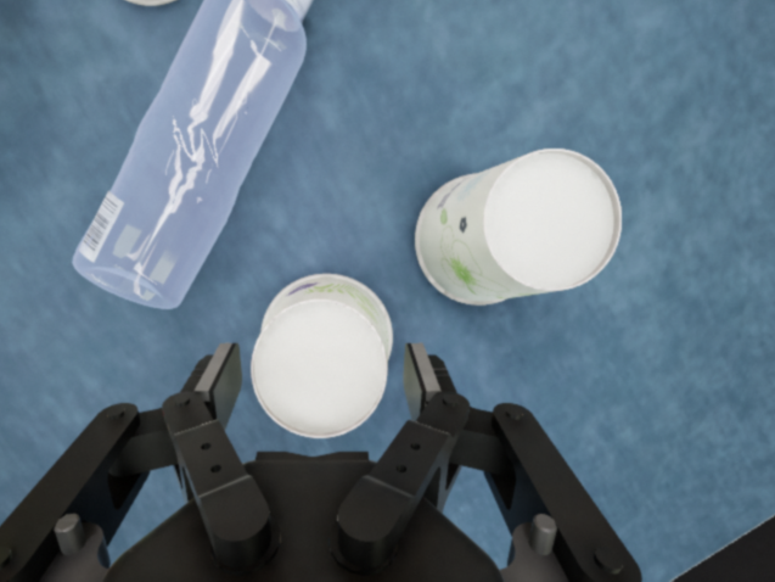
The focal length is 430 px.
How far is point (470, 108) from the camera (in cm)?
24.7
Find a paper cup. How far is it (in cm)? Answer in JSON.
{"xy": [331, 335], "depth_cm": 16.9}
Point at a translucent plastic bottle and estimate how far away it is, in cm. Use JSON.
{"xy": [142, 262], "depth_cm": 19.7}
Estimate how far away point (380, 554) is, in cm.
8.7
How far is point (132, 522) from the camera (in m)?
0.253
